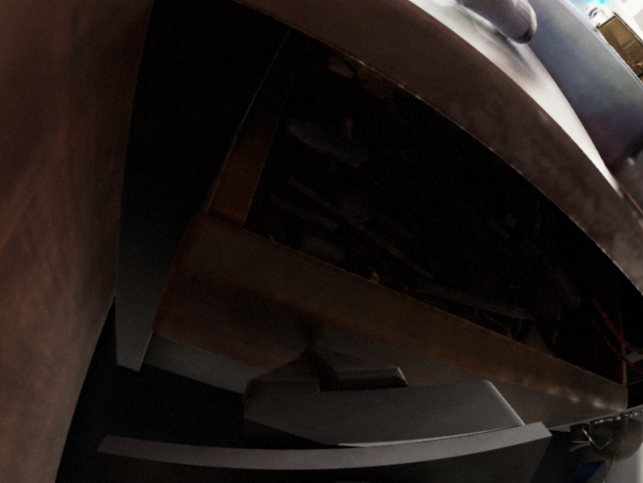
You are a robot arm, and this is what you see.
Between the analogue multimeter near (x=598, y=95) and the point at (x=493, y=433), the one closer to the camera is the point at (x=493, y=433).
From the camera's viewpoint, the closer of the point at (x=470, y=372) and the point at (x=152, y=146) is the point at (x=152, y=146).
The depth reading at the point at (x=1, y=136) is 11.2 cm.
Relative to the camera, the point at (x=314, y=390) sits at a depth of 9.1 cm.
